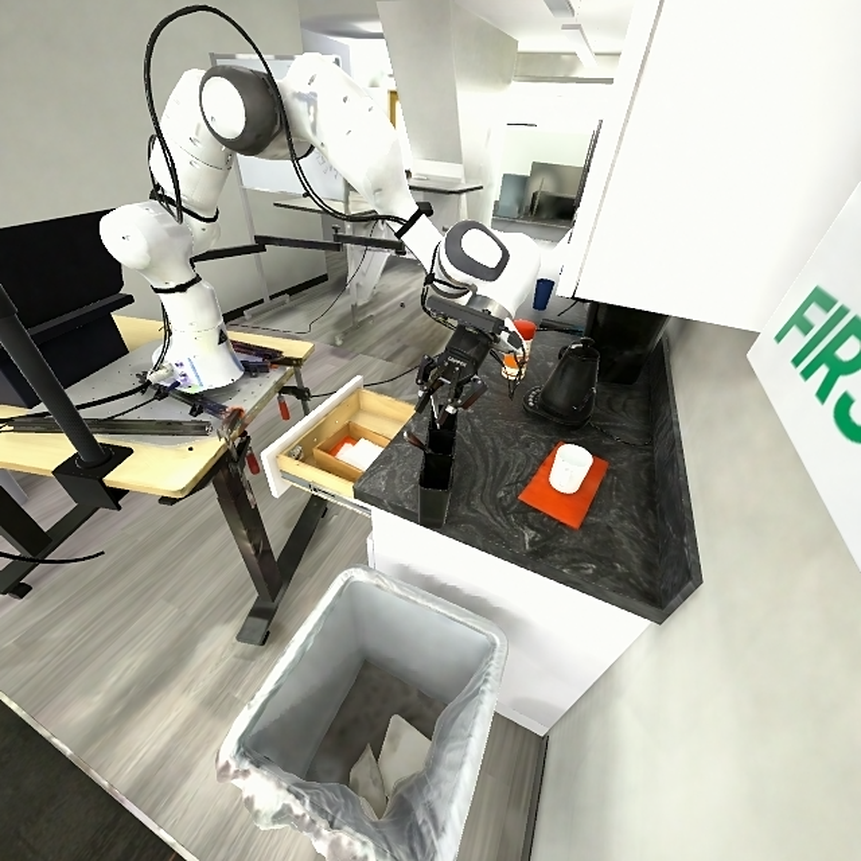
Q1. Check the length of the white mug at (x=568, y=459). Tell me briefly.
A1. It's 10.5 centimetres long.

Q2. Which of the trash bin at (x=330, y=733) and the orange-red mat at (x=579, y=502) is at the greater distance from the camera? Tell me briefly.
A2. The trash bin is the farther one.

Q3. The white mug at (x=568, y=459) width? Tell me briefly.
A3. Maybe 6.8 centimetres.

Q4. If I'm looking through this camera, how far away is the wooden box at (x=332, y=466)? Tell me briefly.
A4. Somewhere near 99.0 centimetres.

